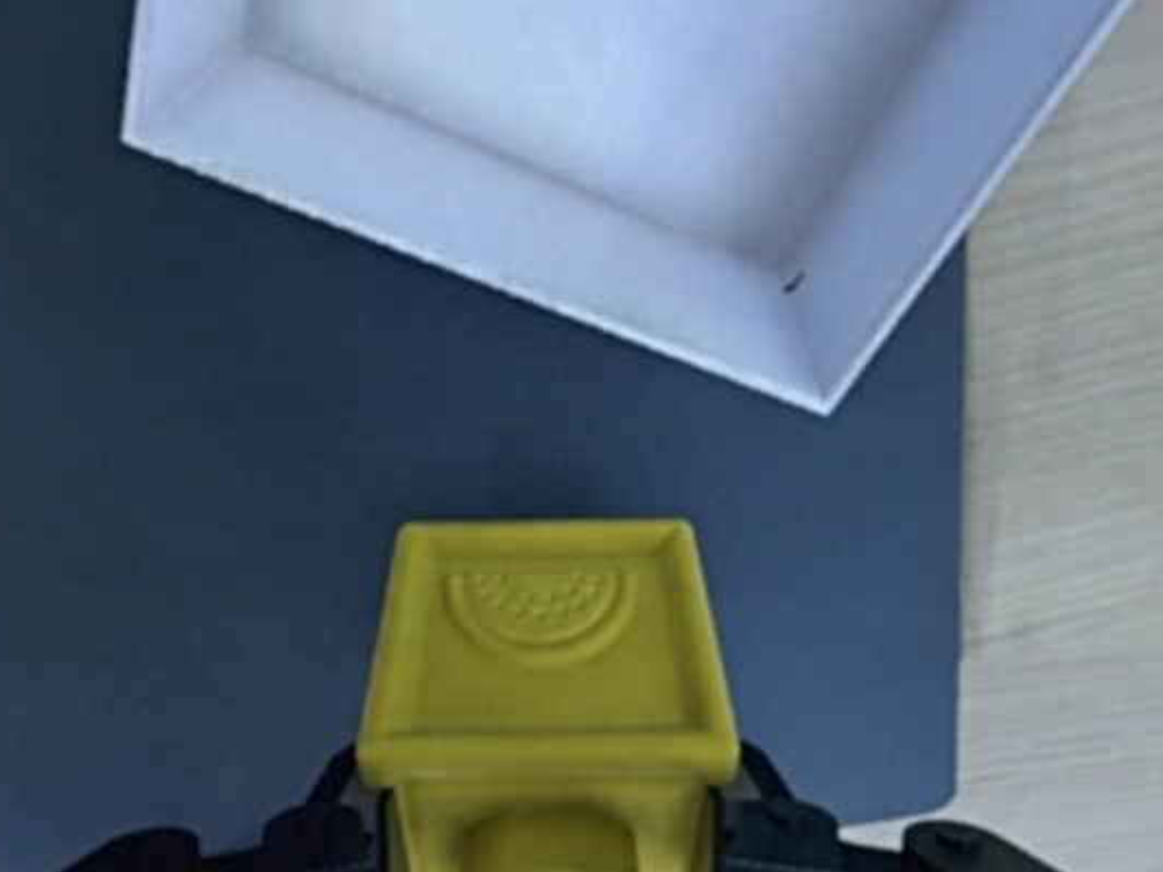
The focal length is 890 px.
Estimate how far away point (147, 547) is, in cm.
20.2
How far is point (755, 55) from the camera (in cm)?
13.6
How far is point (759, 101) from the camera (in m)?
0.140
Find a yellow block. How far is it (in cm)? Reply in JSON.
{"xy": [488, 652], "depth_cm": 13.6}
